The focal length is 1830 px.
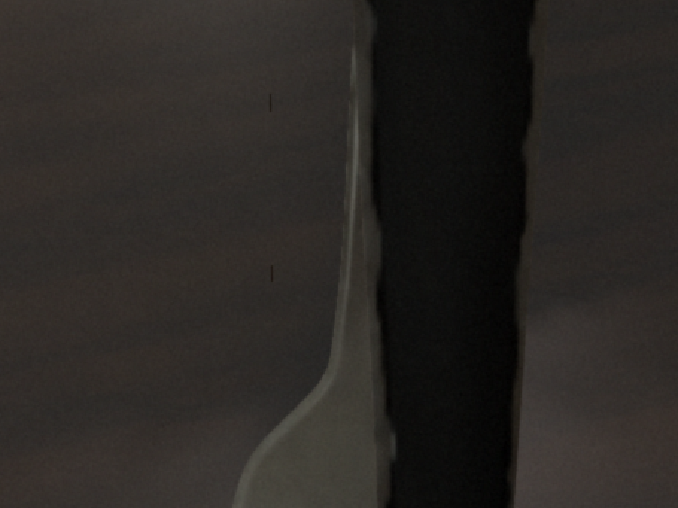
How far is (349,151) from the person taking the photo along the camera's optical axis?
18.4cm

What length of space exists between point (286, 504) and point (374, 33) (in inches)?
4.56

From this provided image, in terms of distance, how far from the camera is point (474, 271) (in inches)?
3.86

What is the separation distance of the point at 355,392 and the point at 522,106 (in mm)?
101

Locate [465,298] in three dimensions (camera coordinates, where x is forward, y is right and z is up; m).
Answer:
(0.098, 0.007, -0.002)

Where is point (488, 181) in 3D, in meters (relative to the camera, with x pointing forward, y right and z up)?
(0.097, 0.008, 0.004)

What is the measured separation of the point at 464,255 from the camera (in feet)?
0.321

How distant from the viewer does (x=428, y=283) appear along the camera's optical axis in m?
0.098

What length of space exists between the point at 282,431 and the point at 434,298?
0.102 meters

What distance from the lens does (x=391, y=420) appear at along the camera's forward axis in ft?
0.329

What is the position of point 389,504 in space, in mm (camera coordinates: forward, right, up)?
(101, 3, -14)

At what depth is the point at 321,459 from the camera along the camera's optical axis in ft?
0.660

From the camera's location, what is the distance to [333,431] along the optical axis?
19.9 centimetres

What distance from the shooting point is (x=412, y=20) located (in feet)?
0.312

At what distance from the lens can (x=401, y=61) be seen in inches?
3.76
